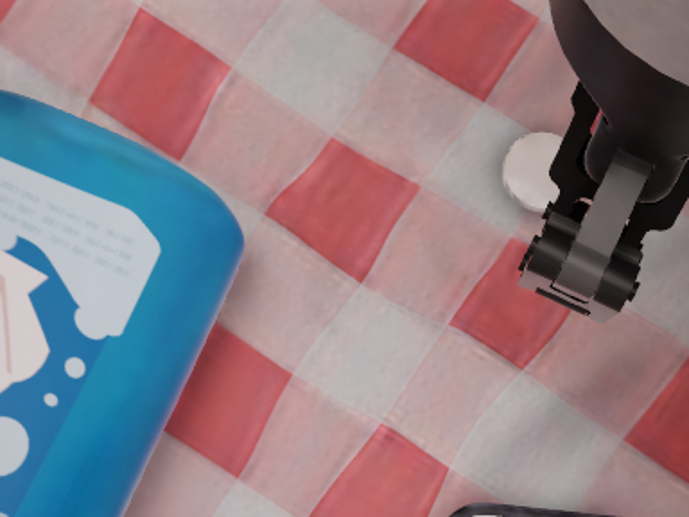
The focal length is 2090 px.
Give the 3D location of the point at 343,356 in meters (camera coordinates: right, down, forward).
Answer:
(0.000, 0.034, 0.726)

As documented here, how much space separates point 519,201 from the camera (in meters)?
0.74

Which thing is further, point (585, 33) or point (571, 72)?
point (571, 72)

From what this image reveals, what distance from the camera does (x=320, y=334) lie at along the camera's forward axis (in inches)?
28.66

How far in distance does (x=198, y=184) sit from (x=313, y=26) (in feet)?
0.34

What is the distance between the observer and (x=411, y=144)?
2.465 ft

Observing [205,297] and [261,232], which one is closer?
[205,297]

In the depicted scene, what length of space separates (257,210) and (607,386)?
0.14 meters

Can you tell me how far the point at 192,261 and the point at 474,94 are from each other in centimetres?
14.1

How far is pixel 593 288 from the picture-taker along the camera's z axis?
48.5 centimetres

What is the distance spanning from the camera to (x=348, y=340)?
0.73 m

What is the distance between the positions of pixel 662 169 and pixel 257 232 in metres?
0.28

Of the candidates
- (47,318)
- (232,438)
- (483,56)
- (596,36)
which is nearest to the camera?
(596,36)

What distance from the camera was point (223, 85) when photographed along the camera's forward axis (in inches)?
29.65

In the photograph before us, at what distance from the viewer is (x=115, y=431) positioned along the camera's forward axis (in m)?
0.66

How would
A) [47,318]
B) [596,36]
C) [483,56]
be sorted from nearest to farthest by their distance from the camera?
[596,36] → [47,318] → [483,56]

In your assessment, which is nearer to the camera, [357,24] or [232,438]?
[232,438]

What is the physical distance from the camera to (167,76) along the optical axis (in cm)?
75.3

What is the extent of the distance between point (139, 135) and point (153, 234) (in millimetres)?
83

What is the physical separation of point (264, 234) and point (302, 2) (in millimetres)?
90

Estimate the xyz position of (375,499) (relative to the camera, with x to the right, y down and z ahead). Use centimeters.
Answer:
(1.1, 8.2, 71.2)

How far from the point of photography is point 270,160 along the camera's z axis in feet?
2.45

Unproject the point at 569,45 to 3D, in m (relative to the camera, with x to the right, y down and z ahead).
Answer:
(0.050, -0.047, 0.466)
